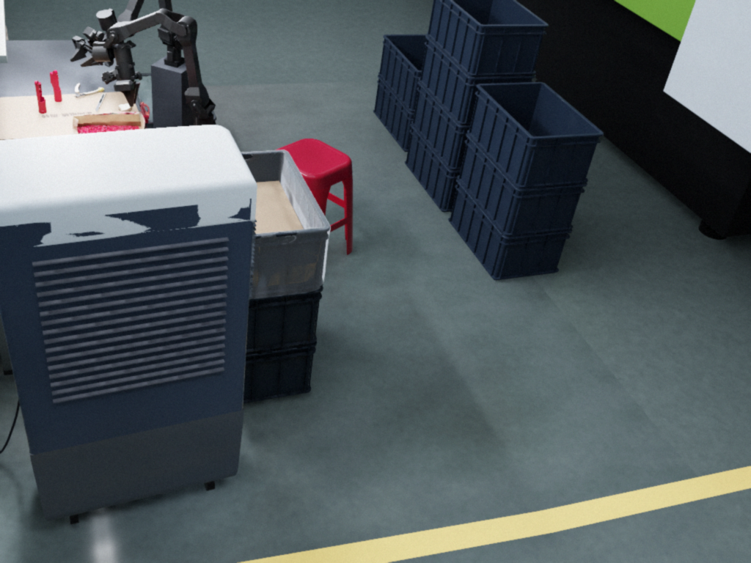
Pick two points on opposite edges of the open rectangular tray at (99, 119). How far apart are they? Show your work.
True span ≈ 24.3 cm
Edge pixels: (72, 124), (144, 119)
Span in pixels = √((144 - 72)² + (124 - 119)²) = 72 px
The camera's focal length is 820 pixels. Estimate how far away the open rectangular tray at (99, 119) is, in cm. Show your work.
Depth = focal length × true span / span in pixels = 820 × 24.3 / 72 = 276.8 cm
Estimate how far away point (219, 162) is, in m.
2.000
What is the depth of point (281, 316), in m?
2.820
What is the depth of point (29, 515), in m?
2.521
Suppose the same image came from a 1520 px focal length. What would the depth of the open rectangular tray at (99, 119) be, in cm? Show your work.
Depth = focal length × true span / span in pixels = 1520 × 24.3 / 72 = 513.0 cm
